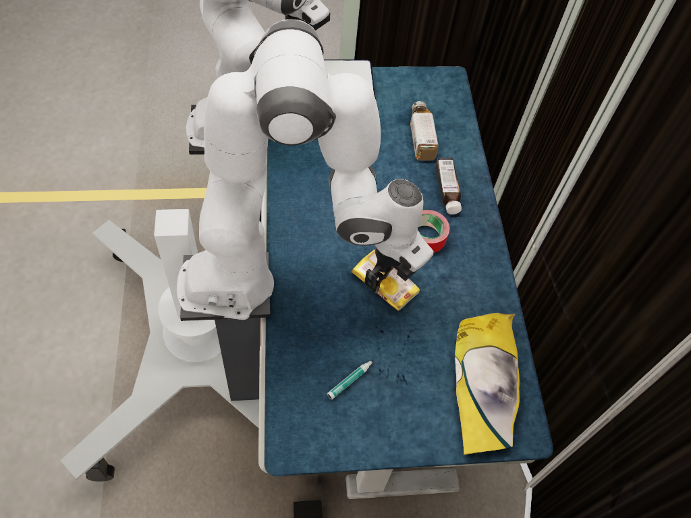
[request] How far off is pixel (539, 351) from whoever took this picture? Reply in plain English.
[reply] By my estimate, pixel (539, 351) is 1.90 m from the camera.
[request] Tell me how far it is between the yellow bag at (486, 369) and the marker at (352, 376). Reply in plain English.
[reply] A string stretched from the yellow bag at (486, 369) to the marker at (352, 376) would measure 0.29 m.
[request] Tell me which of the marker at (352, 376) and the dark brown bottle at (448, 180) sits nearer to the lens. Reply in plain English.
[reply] Of the marker at (352, 376) and the dark brown bottle at (448, 180), the camera is closer to the marker.
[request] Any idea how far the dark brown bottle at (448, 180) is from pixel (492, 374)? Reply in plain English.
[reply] Going straight from the dark brown bottle at (448, 180) to pixel (492, 374) covers 0.55 m.
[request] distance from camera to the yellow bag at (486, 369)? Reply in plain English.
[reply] The yellow bag at (486, 369) sits 1.47 m from the camera.
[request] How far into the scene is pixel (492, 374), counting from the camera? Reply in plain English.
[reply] Pixel (492, 374) has a depth from the camera of 1.46 m.
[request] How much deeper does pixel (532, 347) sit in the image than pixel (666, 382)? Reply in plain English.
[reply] The difference in camera distance, pixel (532, 347) minus pixel (666, 382), is 0.62 m.
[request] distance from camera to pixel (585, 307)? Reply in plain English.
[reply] Seen from the camera, pixel (585, 307) lies at a depth of 1.62 m.
